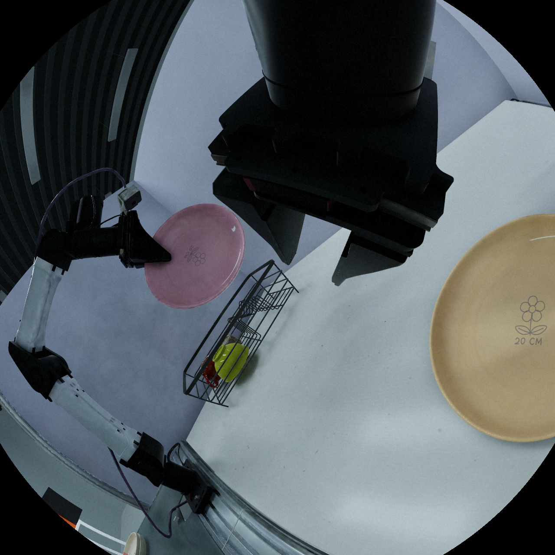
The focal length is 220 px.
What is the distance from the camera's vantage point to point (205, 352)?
29.85 inches

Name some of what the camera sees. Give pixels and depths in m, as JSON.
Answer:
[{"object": "pink plate", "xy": [206, 243], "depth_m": 0.387}, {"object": "dark wire dish rack", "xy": [187, 393], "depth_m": 0.423}]

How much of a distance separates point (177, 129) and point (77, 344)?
0.81 m

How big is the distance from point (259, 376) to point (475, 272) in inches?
17.87

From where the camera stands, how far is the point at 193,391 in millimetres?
670

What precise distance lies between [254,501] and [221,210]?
18.80 inches

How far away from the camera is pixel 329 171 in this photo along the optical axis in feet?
0.18

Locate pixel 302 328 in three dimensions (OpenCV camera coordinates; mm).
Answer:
(53, 107, 461)

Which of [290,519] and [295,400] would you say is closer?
[290,519]

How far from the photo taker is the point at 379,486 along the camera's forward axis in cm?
11.9

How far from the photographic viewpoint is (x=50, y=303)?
0.901ft

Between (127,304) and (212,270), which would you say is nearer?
(212,270)

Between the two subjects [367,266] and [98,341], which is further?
[98,341]

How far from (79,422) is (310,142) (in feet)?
1.71

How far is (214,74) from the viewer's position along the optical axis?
1.430 feet

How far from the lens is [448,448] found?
0.328 feet

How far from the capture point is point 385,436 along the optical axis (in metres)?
0.16

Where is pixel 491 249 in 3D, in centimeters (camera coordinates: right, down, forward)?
(22.6, -2.9, 15.6)
